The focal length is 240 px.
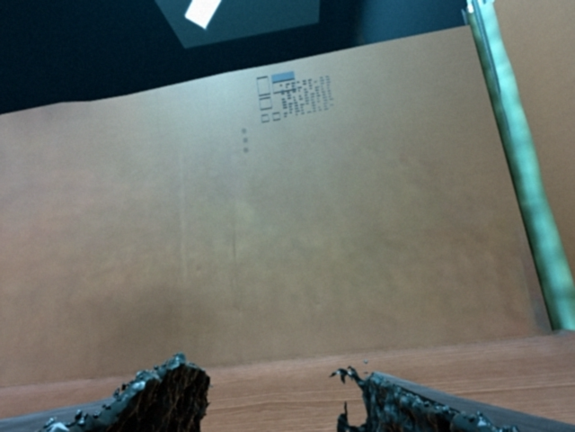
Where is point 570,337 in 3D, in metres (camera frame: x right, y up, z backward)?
(0.572, -0.244, -0.484)

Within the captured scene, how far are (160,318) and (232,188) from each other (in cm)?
36.2

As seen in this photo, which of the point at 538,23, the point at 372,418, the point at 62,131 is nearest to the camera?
the point at 372,418

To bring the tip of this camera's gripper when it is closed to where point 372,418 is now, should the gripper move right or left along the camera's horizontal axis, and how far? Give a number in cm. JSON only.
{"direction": "right", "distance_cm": 2.3}

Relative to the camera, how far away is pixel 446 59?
59.9 centimetres

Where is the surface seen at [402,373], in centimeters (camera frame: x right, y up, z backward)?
(20.9, -28.5, -43.7)

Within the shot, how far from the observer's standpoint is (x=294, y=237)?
58.4cm

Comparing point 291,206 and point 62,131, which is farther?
point 62,131

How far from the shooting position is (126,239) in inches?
24.44

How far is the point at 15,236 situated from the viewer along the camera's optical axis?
2.148 feet

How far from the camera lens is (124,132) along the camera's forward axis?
0.661 m

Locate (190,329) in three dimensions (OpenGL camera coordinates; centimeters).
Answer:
(-23.4, -27.3, -57.7)

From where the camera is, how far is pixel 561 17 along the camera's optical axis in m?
0.463

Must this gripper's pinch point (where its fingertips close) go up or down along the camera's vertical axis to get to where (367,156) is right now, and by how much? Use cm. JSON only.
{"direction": "up", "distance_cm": 20.2}

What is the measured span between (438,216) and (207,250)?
55.7cm

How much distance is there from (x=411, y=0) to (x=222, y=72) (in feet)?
1.966

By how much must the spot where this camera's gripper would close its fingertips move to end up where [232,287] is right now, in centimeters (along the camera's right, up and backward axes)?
(-13.3, -11.7, -50.4)

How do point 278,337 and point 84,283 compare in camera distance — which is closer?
point 278,337

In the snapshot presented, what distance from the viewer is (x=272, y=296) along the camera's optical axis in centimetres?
57.0

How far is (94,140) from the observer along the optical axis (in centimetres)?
66.7

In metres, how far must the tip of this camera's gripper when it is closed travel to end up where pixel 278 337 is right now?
0.532

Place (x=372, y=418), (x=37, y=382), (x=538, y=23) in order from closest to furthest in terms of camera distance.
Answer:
(x=372, y=418) < (x=538, y=23) < (x=37, y=382)

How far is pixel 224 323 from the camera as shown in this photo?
1.874 ft

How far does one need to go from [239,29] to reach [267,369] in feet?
3.097

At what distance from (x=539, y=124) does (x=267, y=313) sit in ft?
2.446

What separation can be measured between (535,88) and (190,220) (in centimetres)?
85.1

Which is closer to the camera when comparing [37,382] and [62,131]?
[37,382]
